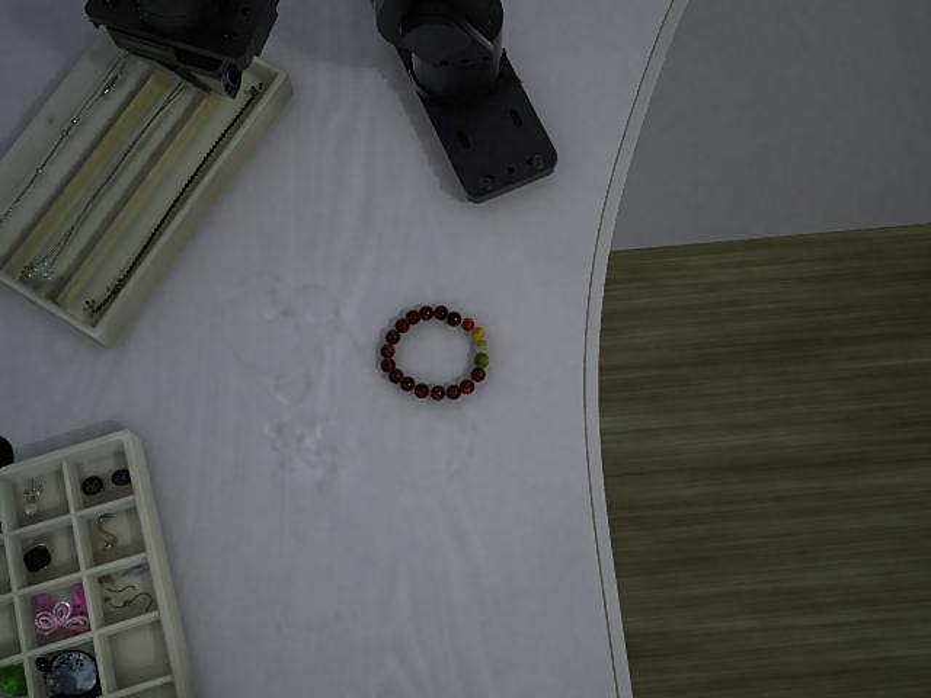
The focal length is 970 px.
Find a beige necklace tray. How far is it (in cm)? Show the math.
Location: (24, 236)
Endpoints: (43, 105), (203, 220)
Size in pixels = sqrt((203 - 43)^2 + (220 - 105)^2) = 197 px
Actual size: about 13.9 cm
Distance from the camera = focal length * actual size / size in pixels = 970 * 13.9 / 197 = 68.4 cm
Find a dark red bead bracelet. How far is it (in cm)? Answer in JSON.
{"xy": [440, 390], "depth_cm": 63.7}
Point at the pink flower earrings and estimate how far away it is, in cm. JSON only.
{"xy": [51, 627], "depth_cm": 58.9}
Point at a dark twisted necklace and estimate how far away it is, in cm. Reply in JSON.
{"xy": [120, 282], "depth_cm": 66.3}
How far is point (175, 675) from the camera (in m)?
0.57
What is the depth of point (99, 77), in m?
0.71
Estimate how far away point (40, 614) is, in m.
0.59
